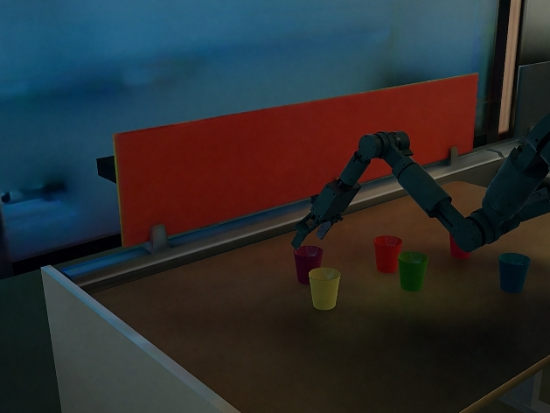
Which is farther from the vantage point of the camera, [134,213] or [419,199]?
[134,213]

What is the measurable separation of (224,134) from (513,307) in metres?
0.903

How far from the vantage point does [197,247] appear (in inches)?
76.78

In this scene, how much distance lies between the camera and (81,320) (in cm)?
160.2

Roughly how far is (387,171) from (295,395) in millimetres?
1283

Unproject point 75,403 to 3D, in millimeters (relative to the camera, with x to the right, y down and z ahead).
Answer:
(-513, 507, 1778)

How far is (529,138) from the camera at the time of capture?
1.169 meters

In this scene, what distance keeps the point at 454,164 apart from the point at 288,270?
42.79 inches

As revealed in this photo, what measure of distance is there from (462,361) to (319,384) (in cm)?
31.1

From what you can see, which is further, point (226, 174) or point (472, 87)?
point (472, 87)

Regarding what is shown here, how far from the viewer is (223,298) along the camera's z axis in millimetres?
1711

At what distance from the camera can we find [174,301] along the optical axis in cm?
170.3

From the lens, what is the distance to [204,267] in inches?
74.67

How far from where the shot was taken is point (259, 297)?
1712 mm

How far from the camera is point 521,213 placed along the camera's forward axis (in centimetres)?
180.7

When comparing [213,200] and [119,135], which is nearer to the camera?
[119,135]

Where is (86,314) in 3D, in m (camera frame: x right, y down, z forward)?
(-0.428, 0.245, 1.570)
